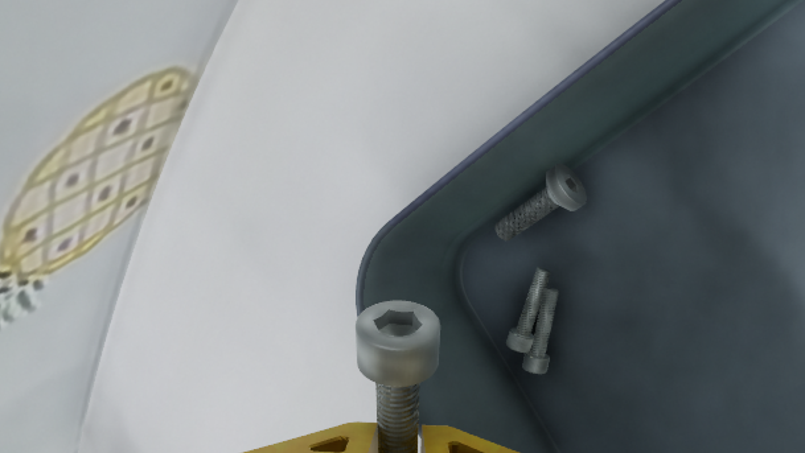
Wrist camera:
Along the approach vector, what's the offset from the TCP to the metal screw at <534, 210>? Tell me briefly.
About 6.9cm.
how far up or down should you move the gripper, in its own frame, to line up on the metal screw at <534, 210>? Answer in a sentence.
It's 1.7cm up in the gripper's frame.
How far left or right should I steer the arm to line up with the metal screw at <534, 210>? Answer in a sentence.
That's 3.4cm right.
